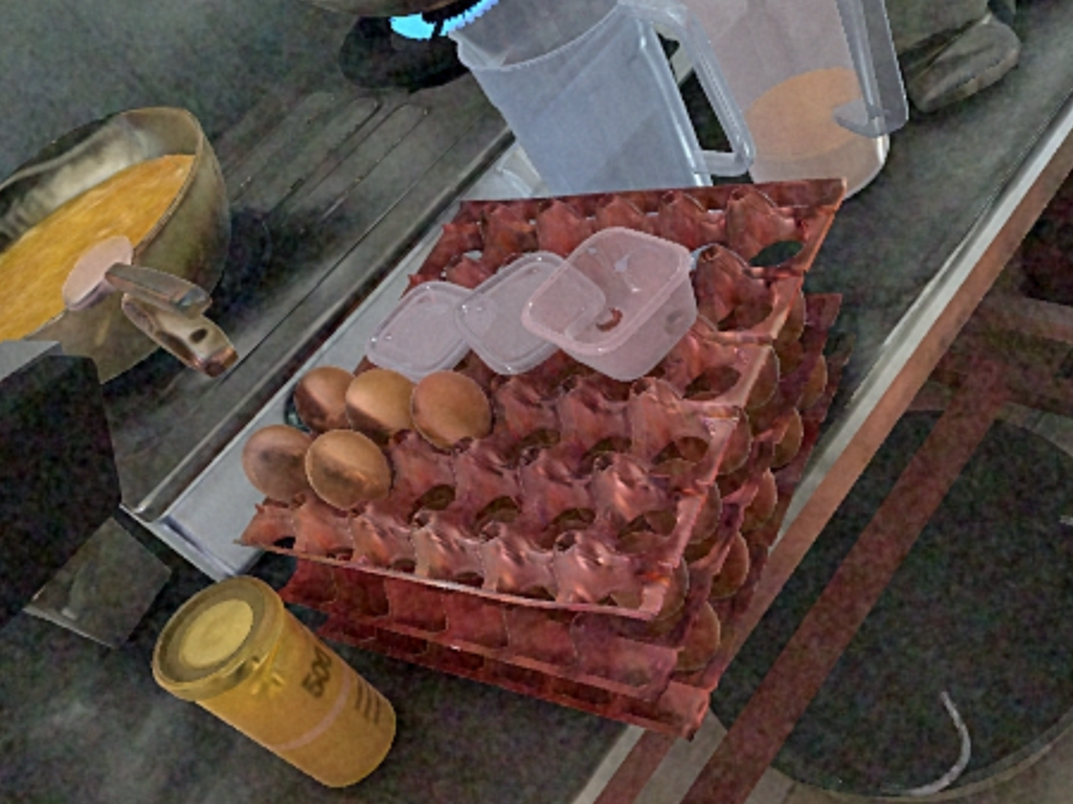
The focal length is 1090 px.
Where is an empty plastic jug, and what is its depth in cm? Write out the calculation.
Position in the image: (592, 22)
Edges: (522, 149), (702, 27)
Apparent size = √((702 − 522)² + (149 − 27)²) = 217 px
Physical size ≈ 15.2 cm
Depth = focal length × physical size / apparent size = 1090 × 15.2 / 217 = 76.4 cm
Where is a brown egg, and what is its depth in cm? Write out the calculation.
Position in the image: (351, 454)
Edges: (310, 480), (383, 456)
Apparent size = √((383 − 310)² + (480 − 456)²) = 77 px
Physical size ≈ 4.1 cm
Depth = focal length × physical size / apparent size = 1090 × 4.1 / 77 = 58.0 cm
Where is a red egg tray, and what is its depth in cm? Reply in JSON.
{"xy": [578, 580], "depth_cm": 51.3}
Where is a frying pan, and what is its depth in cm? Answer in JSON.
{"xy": [199, 258], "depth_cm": 79.6}
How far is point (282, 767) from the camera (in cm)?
69.9
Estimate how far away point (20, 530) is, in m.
0.07
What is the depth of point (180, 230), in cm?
76.9
